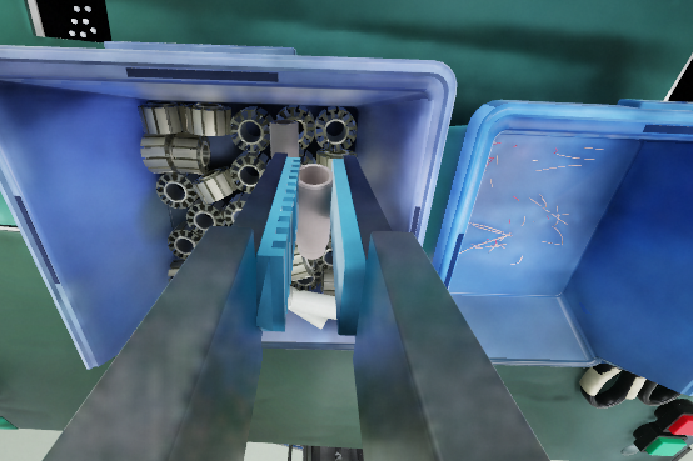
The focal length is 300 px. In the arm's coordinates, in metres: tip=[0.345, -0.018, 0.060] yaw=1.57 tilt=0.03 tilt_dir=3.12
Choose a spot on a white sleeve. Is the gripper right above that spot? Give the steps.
White sleeve: at (318, 309)
Going straight down, the gripper lands at: (315, 141)
Gap right in the picture ≈ 0.004 m
Gap up in the picture ≈ -0.075 m
Picture right, in the arm's axes = (cos(yaw), sin(yaw)) = (cos(1.57), sin(1.57)) = (0.001, 1.000)
Picture up, in the arm's axes = (-sin(yaw), cos(yaw)) = (-1.000, 0.001)
Move = gap right × picture right + gap up × picture up = 0.004 × (0.001, 1.000) + (-0.075) × (-1.000, 0.001) = (0.075, 0.004) m
Goal = tip + move = (0.345, -0.018) + (0.075, 0.004) = (0.420, -0.014) m
Length of the move = √(0.075² + 0.004²) = 0.075 m
Lined up (within 0.02 m)? 0.075 ≥ 0.02, so no
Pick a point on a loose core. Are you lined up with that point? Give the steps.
Loose core: at (199, 123)
Going straight down, the gripper lands at: (315, 141)
Gap right in the picture ≈ -0.044 m
Gap up in the picture ≈ 0.009 m
Picture right, in the arm's axes = (cos(yaw), sin(yaw)) = (cos(1.57), sin(1.57)) = (0.001, 1.000)
Picture up, in the arm's axes = (-sin(yaw), cos(yaw)) = (-1.000, 0.001)
Move = gap right × picture right + gap up × picture up = -0.044 × (0.001, 1.000) + 0.009 × (-1.000, 0.001) = (-0.009, -0.044) m
Goal = tip + move = (0.345, -0.018) + (-0.009, -0.044) = (0.336, -0.062) m
Length of the move = √((-0.009)² + (-0.044)²) = 0.045 m
Lined up (within 0.02 m)? 0.045 ≥ 0.02, so no
